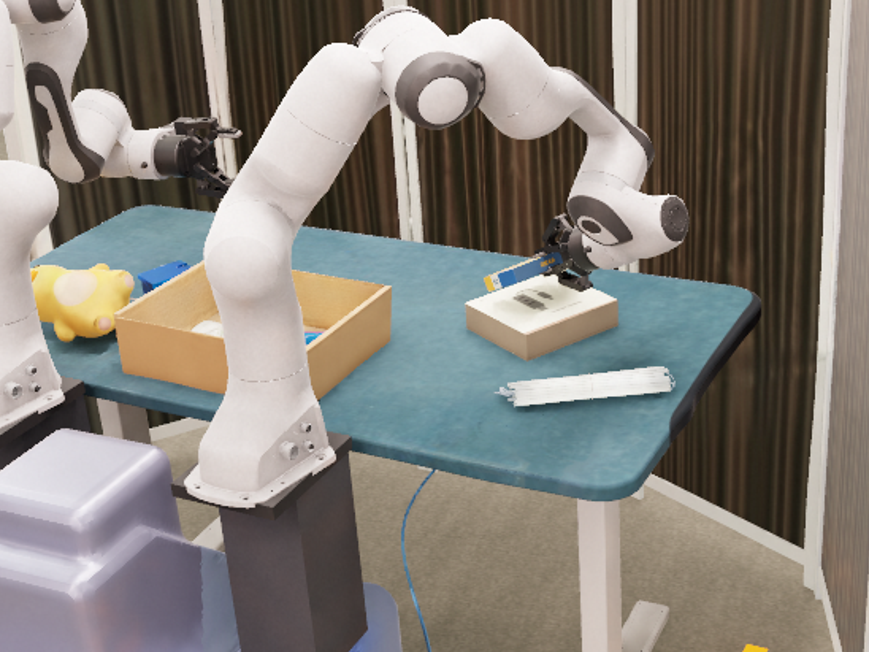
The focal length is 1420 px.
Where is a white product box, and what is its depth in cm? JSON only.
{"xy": [552, 310], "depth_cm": 238.6}
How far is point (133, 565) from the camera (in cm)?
197.9
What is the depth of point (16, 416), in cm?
216.8
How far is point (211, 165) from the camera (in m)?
2.54
